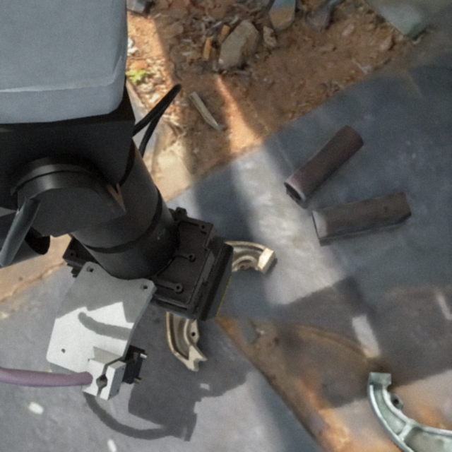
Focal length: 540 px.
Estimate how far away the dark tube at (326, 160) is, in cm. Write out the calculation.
Real span ≈ 8.2 cm
Endpoints: (291, 194), (356, 132)
Span in pixels = √((356 - 291)² + (194 - 132)²) = 90 px
Depth = focal length × real span / span in pixels = 540 × 8.2 / 90 = 49.2 cm
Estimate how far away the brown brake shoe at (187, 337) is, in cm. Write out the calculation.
Real span ≈ 2.8 cm
Endpoints: (168, 343), (199, 335)
Span in pixels = √((199 - 168)² + (343 - 335)²) = 32 px
Depth = focal length × real span / span in pixels = 540 × 2.8 / 32 = 47.2 cm
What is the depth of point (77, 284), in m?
0.356
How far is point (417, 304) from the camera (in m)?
0.464
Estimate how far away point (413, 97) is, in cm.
52.4
